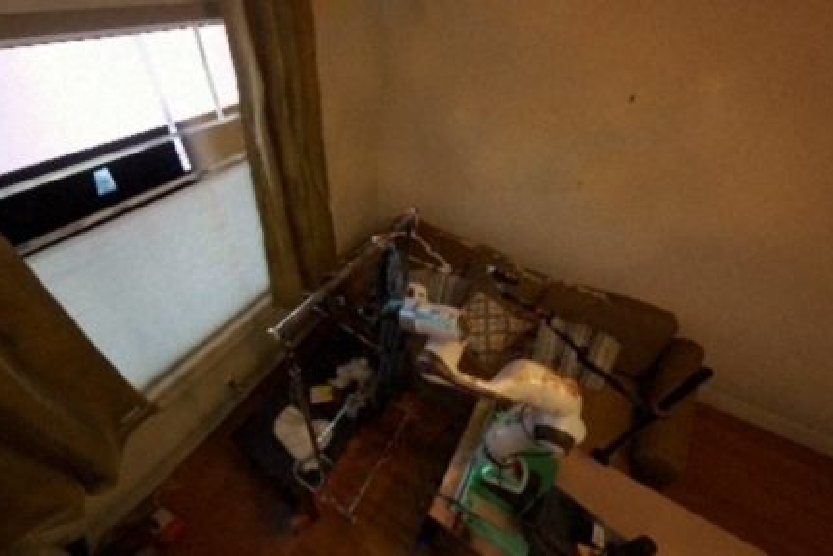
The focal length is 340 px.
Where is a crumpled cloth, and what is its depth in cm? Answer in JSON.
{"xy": [355, 367], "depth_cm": 209.6}
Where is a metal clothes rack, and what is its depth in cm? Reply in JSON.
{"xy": [292, 317], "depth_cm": 91.3}
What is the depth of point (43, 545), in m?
1.268
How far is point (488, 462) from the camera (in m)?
1.387
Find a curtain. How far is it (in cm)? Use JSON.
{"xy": [292, 122], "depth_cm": 159.1}
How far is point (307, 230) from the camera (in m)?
1.892
